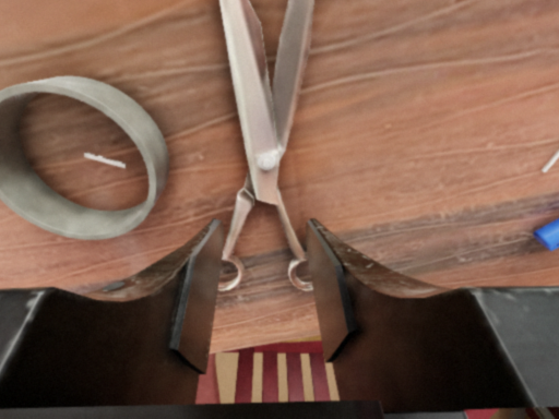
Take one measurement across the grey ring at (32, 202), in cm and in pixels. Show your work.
Actual size ≈ 7.1 cm
Edges: (28, 221), (110, 85)
Size in the image = √((110 − 28)² + (221 − 85)²) = 159 px
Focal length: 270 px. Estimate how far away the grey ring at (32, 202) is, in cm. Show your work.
Distance from the camera = focal length × actual size / size in the image = 270 × 7.1 / 159 = 12.1 cm
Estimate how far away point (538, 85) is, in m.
0.122
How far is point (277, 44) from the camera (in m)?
0.111
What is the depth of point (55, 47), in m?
0.109
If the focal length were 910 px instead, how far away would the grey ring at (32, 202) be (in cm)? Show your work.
Distance from the camera = focal length × actual size / size in the image = 910 × 7.1 / 159 = 40.6 cm
